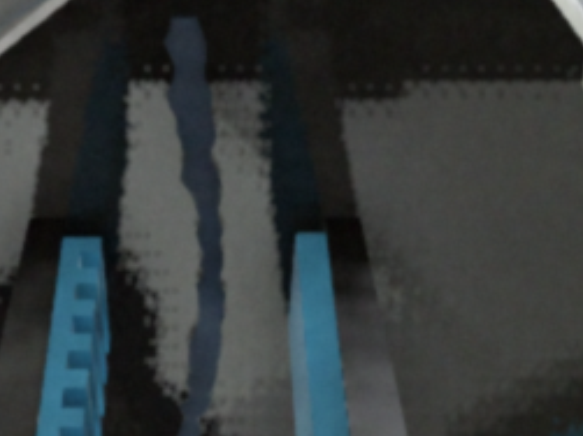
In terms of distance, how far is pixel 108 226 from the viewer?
0.367 ft

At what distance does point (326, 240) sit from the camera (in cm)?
11.0

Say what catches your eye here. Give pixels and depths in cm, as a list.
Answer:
- long thin dark strip (191, 126): 10.3 cm

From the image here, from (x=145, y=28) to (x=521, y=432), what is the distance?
0.070m

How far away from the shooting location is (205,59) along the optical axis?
99 mm

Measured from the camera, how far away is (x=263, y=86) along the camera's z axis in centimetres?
10.3

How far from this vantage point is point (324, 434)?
0.095m

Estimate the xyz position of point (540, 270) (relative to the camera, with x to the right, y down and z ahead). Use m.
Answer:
(0.026, 0.005, 0.120)

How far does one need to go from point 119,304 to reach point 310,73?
0.035m

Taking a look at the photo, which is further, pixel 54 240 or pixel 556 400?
pixel 556 400

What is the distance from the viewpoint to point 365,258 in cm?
10.8

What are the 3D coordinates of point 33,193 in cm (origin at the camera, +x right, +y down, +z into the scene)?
(-2.6, -0.2, 10.9)

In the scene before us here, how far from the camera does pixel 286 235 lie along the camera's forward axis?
0.375 feet

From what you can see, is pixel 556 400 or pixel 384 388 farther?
pixel 556 400

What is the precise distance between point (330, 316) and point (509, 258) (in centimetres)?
2.5

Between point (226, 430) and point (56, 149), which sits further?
point (226, 430)

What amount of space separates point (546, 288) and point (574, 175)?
1.5cm

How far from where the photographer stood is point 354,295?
0.105m
